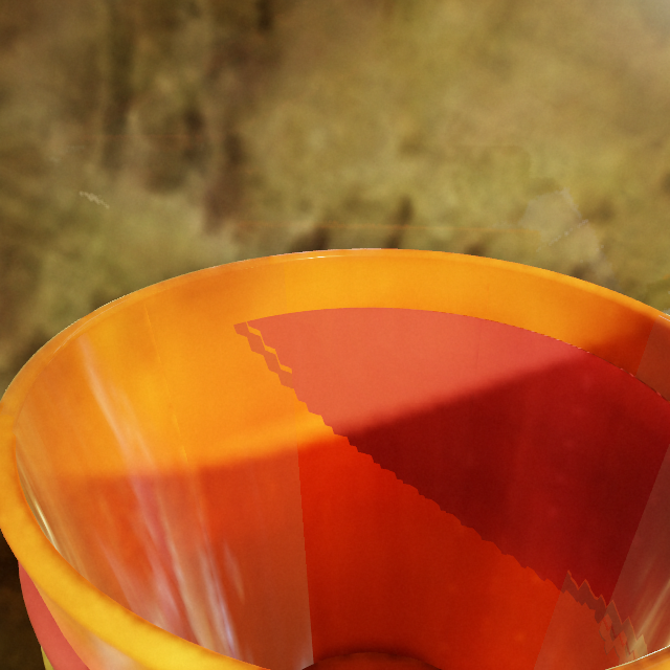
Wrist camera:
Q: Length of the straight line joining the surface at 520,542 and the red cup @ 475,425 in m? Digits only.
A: 0.021
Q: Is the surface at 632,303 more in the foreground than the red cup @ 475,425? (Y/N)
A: Y
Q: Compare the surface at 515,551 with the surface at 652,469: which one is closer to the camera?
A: surface at 652,469
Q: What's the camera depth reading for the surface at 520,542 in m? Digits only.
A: 0.101
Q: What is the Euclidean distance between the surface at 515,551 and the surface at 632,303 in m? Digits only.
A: 0.047
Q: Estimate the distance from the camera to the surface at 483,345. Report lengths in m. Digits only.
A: 0.096
